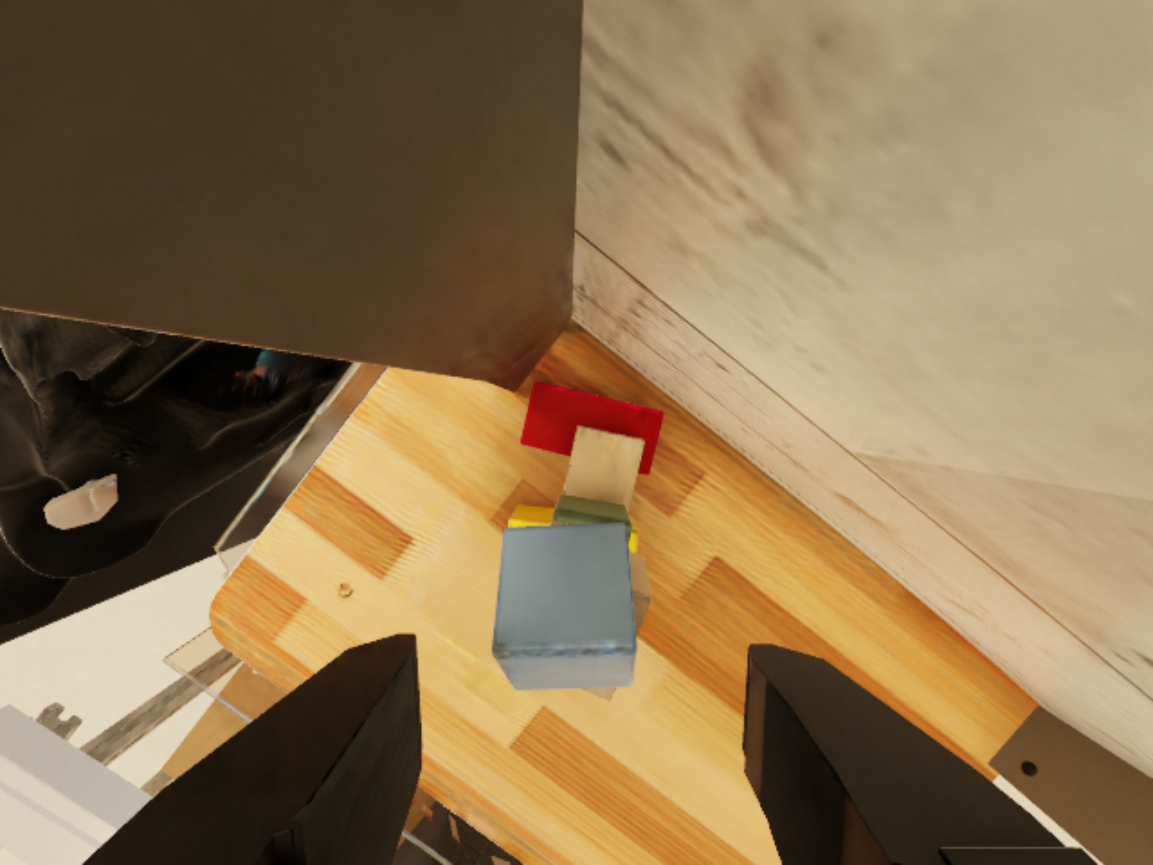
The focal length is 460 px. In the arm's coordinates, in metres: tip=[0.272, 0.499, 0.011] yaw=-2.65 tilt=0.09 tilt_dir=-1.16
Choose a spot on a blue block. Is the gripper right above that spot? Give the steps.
Blue block: at (566, 579)
Going straight down, the gripper lands at: (582, 649)
Offset right in the picture ≈ -0.003 m
Offset up in the picture ≈ 0.011 m
Picture right, in the arm's axes = (cos(yaw), sin(yaw)) = (cos(-2.65), sin(-2.65)) = (-0.882, -0.472)
Picture up, in the arm's axes = (-sin(yaw), cos(yaw)) = (0.472, -0.882)
Move = offset right * picture right + offset up * picture up = -0.003 * (-0.882, -0.472) + 0.011 * (0.472, -0.882) = (0.008, -0.008) m
New position = tip + move = (0.272, 0.499) + (0.008, -0.008) = (0.280, 0.491) m
Distance to move = sqrt(0.008^2 + (-0.008)^2) = 0.011 m
Lined up (within 0.02 m)? 0.011 < 0.02, so yes
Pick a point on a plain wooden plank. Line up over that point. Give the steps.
Plain wooden plank: at (604, 458)
Going straight down, the gripper lands at: (582, 649)
Offset right in the picture ≈ 0.012 m
Offset up in the picture ≈ 0.027 m
Picture right, in the arm's axes = (cos(yaw), sin(yaw)) = (cos(-2.65), sin(-2.65)) = (-0.882, -0.472)
Picture up, in the arm's axes = (-sin(yaw), cos(yaw)) = (0.472, -0.882)
Move = offset right * picture right + offset up * picture up = 0.012 * (-0.882, -0.472) + 0.027 * (0.472, -0.882) = (0.002, -0.029) m
New position = tip + move = (0.272, 0.499) + (0.002, -0.029) = (0.274, 0.470) m
Distance to move = sqrt(0.002^2 + (-0.029)^2) = 0.029 m
Already lined up (within 0.02 m)? 0.029 >= 0.02, so no
